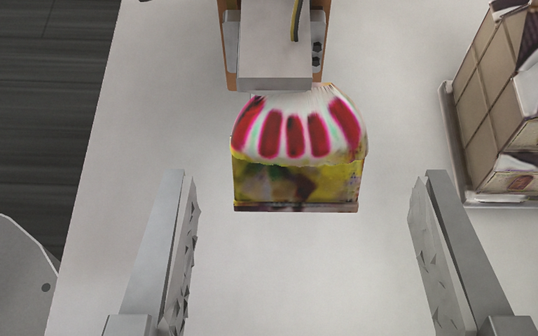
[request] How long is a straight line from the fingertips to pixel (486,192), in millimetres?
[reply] 255 millimetres
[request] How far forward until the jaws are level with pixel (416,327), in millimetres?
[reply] 75 millimetres
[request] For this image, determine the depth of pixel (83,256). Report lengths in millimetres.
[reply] 330 millimetres
